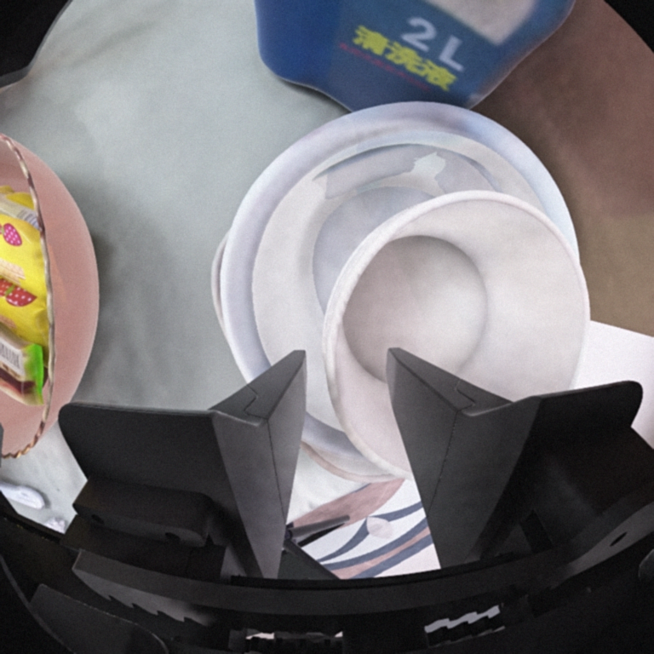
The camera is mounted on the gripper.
Prompt: Find which of the point at [262, 378] and the white basin at pixel [375, 166] lies farther from the camera.
Response: The white basin at pixel [375, 166] is further away.

Prompt: Find which of the point at [524, 355] and the point at [104, 295] lies farther from the camera.
Response: The point at [104, 295] is further away.

Prompt: Find which of the point at [289, 337] and the point at [327, 295] lies farther from the camera.
Response: The point at [327, 295] is further away.

Prompt: Find which of the point at [577, 283] and the point at [54, 134] lies farther from the camera.
Response: The point at [54, 134] is further away.

Prompt: Please determine how far apart the point at [262, 378] and the point at [327, 295] are.
Response: My estimate is 128 millimeters.

Prompt: What's the as-the-crow-flies distance from the point at [577, 283] to the white basin at pixel [375, 166]?
Response: It's about 116 millimeters.

